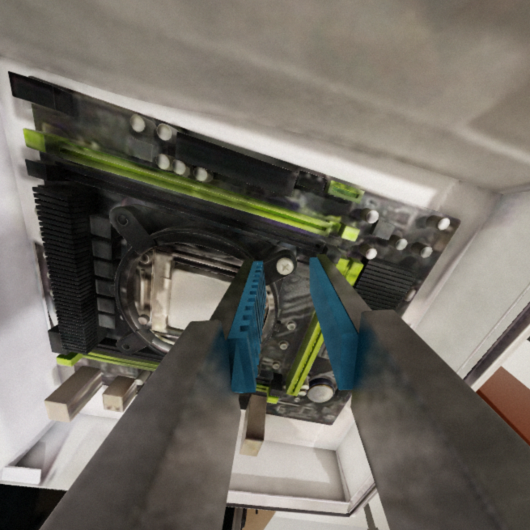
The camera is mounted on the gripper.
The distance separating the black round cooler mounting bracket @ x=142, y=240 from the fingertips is seven centimetres.
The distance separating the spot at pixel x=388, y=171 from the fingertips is eight centimetres.
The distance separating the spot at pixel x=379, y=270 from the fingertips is six centimetres.
